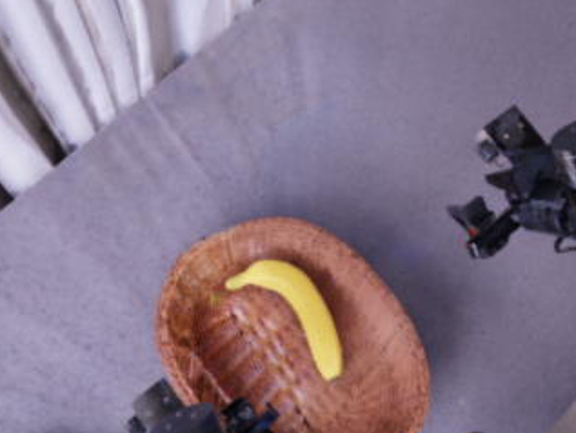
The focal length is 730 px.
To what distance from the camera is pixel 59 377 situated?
967 millimetres

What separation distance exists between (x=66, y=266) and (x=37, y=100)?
0.849 ft

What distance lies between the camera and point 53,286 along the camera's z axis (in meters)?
1.025

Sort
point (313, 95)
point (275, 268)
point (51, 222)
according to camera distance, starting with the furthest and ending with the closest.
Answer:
point (313, 95) > point (51, 222) > point (275, 268)

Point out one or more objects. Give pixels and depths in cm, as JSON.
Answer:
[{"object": "yellow banana", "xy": [280, 271], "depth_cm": 97.1}]

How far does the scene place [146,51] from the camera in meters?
1.120

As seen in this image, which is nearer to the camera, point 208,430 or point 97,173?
point 208,430

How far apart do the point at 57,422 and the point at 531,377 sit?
0.619 m

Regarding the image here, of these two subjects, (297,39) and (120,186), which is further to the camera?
(297,39)

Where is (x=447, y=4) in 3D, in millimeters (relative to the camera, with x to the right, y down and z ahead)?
(259, -344, 1220)

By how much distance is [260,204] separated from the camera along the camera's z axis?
3.515 feet

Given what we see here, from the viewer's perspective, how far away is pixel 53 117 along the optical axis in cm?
109.5

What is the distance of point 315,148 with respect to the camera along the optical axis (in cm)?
111.0

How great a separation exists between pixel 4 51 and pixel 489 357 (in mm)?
771

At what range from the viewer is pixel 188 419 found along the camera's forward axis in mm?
614

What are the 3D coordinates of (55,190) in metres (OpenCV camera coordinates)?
(-0.352, -0.040, 1.093)

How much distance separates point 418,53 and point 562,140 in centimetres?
56.2

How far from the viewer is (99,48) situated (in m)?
1.066
